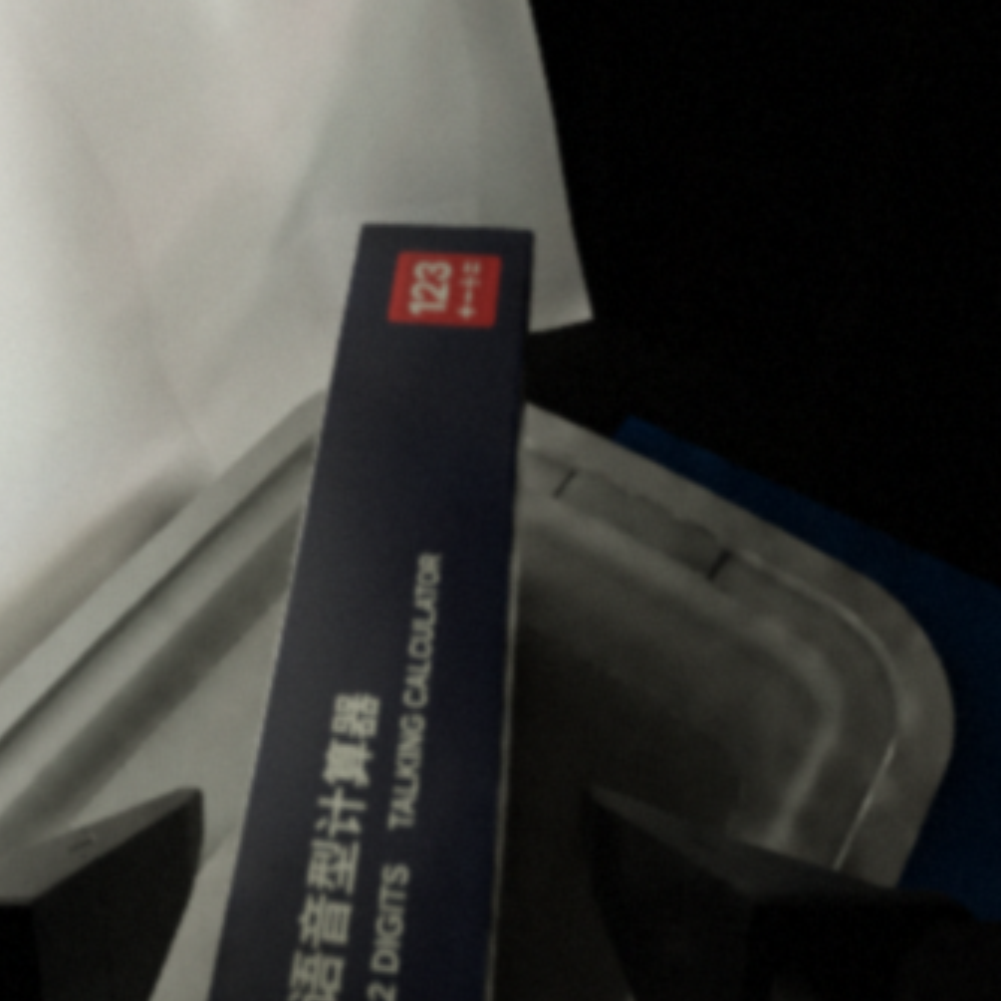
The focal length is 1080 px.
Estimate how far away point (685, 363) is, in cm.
40.3
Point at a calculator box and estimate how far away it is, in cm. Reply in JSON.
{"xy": [300, 963], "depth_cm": 15.2}
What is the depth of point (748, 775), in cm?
30.7
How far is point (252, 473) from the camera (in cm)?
36.1
